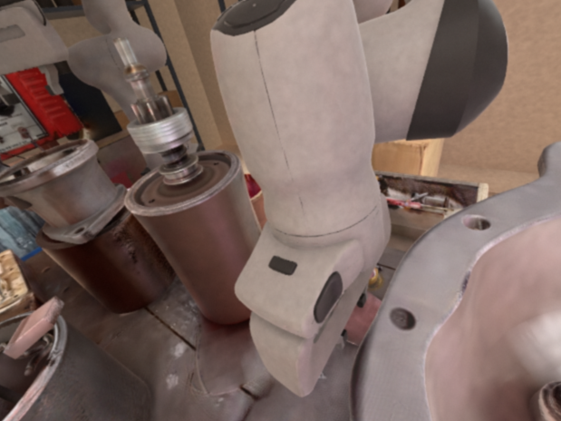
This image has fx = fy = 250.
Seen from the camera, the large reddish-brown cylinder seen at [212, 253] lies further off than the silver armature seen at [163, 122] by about 1.8 inches.
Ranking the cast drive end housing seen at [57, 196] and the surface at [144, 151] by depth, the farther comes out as the cast drive end housing seen at [57, 196].
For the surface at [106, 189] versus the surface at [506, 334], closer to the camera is the surface at [506, 334].
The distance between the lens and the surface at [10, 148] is 30.5 inches.
